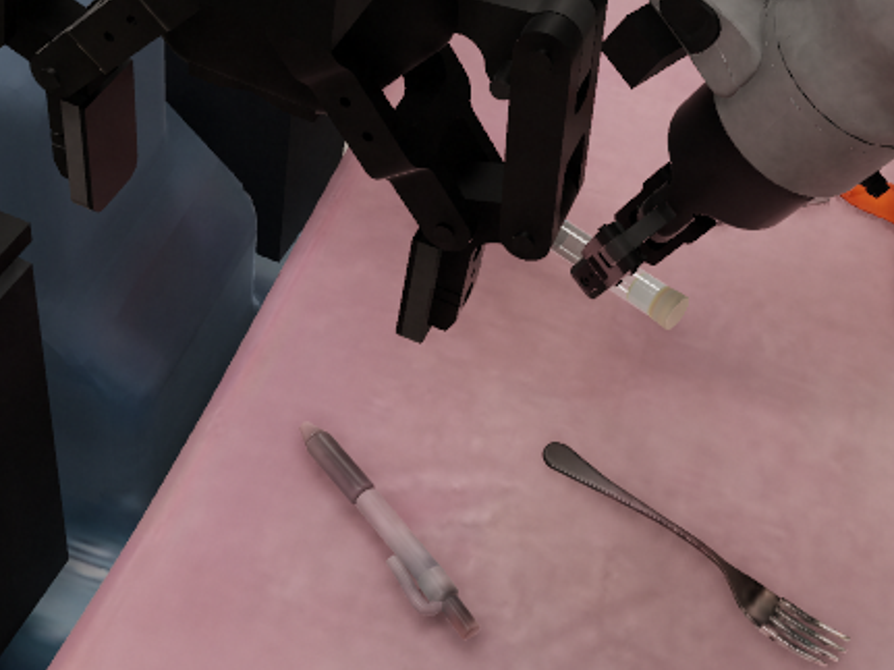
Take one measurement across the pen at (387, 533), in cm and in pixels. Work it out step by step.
Actual size ≈ 14.4 cm
Edges: (304, 423), (466, 638)
Size in the image = √((466 - 304)² + (638 - 423)²) = 269 px
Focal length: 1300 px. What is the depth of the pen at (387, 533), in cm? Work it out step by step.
Depth = focal length · actual size / size in the image = 1300 · 14.4 / 269 = 69.6 cm
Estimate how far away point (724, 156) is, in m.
0.584
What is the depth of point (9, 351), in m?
0.768
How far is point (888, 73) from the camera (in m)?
0.505
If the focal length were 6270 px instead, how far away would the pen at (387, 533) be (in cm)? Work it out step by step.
Depth = focal length · actual size / size in the image = 6270 · 14.4 / 269 = 335.6 cm
